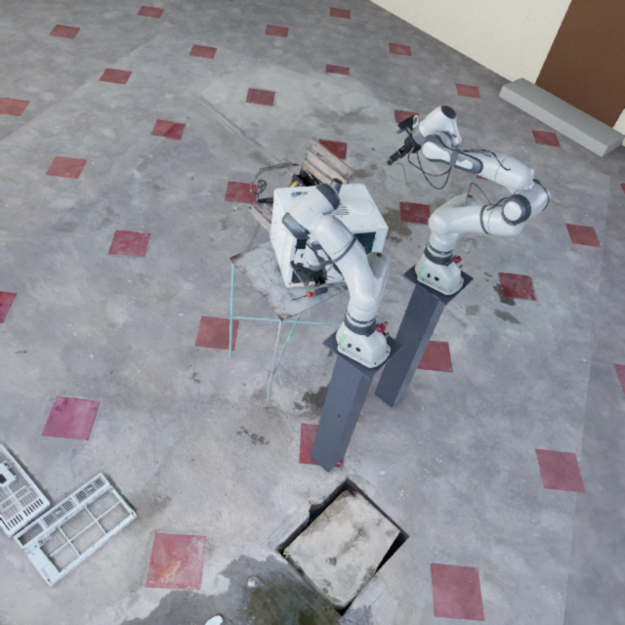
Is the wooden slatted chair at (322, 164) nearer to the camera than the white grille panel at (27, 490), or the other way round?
the white grille panel
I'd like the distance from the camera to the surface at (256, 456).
about 3.05 m
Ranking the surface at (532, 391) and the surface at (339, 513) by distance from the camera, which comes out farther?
the surface at (532, 391)
